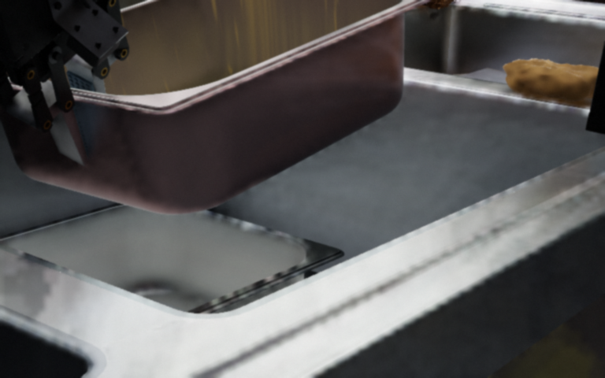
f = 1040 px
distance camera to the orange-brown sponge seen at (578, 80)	85.2 centimeters
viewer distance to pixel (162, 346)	39.7 centimeters
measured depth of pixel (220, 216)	104.0 centimeters
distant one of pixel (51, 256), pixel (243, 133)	pixel (51, 256)
